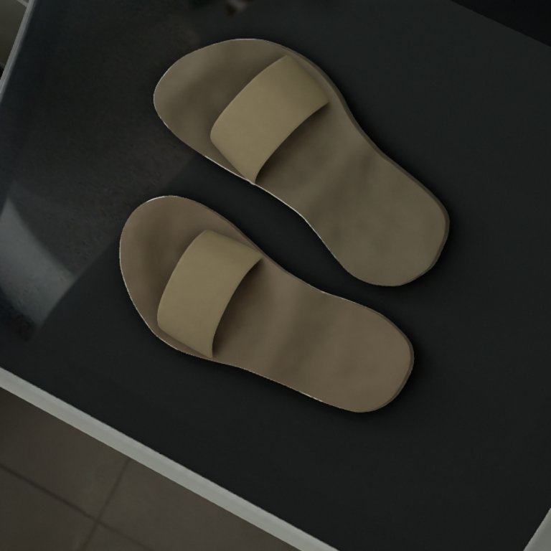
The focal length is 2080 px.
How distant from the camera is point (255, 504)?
1.685 meters

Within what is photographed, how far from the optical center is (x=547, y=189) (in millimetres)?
1605

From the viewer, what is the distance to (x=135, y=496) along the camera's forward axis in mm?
2608

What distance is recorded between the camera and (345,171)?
5.339 ft

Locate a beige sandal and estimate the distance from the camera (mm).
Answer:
(270, 326), 1645 mm

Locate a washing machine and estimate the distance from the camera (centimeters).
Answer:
(283, 529), 168.5 centimeters

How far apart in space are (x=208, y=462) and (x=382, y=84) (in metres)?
0.337

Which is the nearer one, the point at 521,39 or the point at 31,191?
the point at 521,39

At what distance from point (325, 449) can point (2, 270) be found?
12.27 inches

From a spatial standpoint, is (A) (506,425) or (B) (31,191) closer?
(A) (506,425)

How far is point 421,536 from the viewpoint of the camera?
1642 mm

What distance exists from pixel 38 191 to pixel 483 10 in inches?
15.66

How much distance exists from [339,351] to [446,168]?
166 millimetres

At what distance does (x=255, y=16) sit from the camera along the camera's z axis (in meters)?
1.668

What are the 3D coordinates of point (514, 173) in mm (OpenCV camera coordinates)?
(185, -79, 1612)

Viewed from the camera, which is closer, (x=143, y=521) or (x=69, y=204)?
(x=69, y=204)

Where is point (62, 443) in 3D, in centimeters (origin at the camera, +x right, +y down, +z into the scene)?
(-27.0, 21.3, 263.6)

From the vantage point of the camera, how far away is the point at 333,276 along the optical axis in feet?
5.431

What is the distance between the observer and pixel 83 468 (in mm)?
2627
